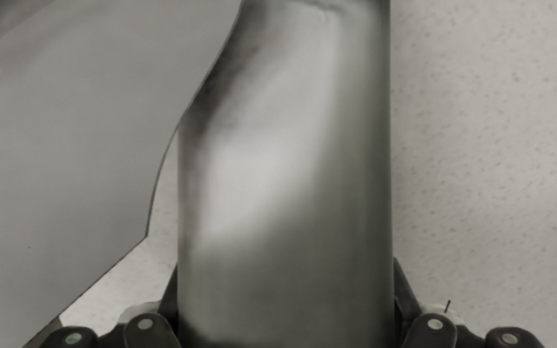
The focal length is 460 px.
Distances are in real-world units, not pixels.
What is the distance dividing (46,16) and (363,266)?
4.16 inches

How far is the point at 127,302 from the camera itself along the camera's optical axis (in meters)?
0.264

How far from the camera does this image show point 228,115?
0.131 metres

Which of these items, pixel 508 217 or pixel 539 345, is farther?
pixel 508 217

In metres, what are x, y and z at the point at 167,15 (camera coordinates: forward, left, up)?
(0.114, 0.027, 0.039)

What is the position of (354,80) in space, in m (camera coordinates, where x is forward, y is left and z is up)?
(0.134, -0.022, 0.027)

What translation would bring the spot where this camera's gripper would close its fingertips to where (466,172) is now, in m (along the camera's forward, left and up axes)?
(0.055, -0.093, 0.037)

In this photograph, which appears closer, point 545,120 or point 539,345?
point 539,345

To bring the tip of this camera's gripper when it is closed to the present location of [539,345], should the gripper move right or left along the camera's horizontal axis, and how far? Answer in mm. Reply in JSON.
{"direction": "right", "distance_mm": 65}

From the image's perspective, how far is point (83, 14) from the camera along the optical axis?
114mm

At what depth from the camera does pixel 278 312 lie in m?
0.129

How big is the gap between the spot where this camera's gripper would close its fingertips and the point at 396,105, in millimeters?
99

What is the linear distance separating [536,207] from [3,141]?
0.797ft

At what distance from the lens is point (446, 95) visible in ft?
0.735

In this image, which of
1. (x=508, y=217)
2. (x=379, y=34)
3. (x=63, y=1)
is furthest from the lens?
(x=508, y=217)

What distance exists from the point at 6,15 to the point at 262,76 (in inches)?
2.57

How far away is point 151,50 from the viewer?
11.4cm

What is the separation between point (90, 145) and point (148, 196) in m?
0.019

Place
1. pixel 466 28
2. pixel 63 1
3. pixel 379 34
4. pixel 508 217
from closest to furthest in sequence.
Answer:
1. pixel 63 1
2. pixel 379 34
3. pixel 466 28
4. pixel 508 217

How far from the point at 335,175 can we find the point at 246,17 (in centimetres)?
5.3

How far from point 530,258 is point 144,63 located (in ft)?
0.765

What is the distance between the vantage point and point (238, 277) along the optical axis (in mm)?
129

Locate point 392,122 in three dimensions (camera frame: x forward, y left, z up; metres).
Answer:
(0.228, -0.057, 0.026)

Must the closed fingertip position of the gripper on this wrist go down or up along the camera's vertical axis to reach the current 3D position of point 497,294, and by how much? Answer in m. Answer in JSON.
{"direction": "down", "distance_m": 0.032}

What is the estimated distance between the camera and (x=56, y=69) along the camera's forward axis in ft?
0.376

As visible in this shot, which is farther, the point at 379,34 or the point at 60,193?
the point at 379,34

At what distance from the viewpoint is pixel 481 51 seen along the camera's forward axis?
21.7 centimetres
